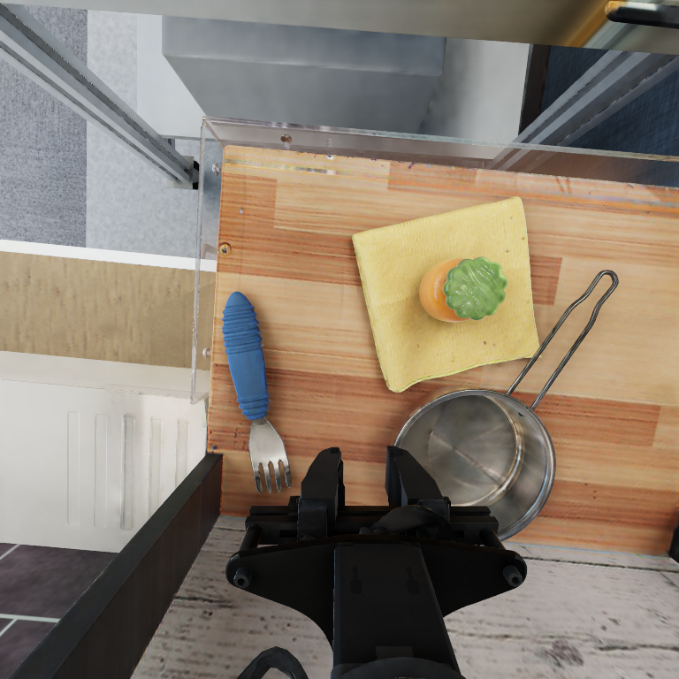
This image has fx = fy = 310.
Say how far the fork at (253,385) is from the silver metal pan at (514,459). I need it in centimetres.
18.6
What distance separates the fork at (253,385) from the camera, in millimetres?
198
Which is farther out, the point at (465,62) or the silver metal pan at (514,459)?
point at (465,62)
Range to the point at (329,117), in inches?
19.3
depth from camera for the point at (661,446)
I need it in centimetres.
21.8
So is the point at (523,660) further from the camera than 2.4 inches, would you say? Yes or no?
yes
